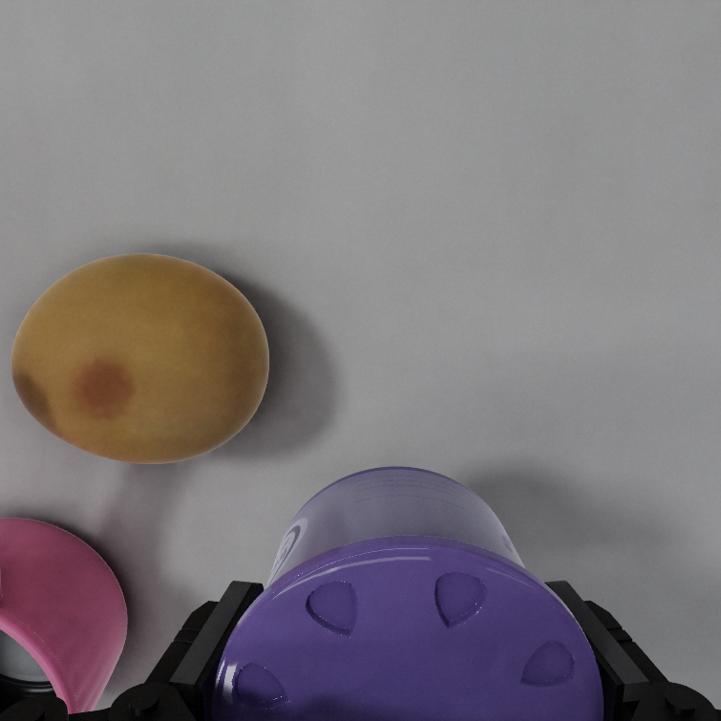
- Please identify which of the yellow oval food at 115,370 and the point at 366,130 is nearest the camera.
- The yellow oval food at 115,370
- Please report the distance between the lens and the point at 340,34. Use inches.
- 8.0 in
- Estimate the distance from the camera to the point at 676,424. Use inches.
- 9.0 in
